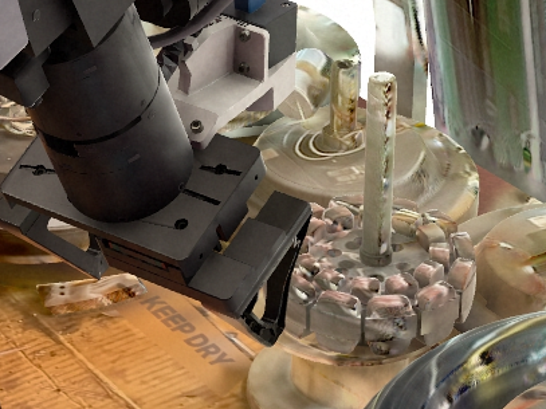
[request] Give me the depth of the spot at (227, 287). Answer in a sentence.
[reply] The spot at (227, 287) sits about 3.3 ft away.
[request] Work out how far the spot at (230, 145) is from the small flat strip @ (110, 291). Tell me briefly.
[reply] Straight line: 1.9 ft.
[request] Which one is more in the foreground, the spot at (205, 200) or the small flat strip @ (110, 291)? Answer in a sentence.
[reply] The spot at (205, 200) is in front.
